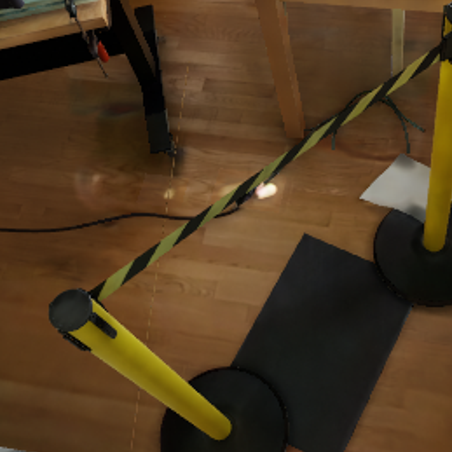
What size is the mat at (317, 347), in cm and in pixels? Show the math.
True size ≈ 49.8 cm
Endpoints: (286, 410), (362, 258)
Size in pixels = √((362 - 286)² + (410 - 258)²) = 170 px
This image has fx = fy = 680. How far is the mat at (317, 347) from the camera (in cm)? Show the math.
Distance = focal length × true size / size in pixels = 680 × 49.8 / 170 = 199.2 cm
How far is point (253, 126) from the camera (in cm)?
231.2
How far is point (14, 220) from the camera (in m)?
2.232
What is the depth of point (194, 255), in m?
2.124
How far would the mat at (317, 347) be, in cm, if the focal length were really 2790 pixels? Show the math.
Distance = focal length × true size / size in pixels = 2790 × 49.8 / 170 = 817.3 cm
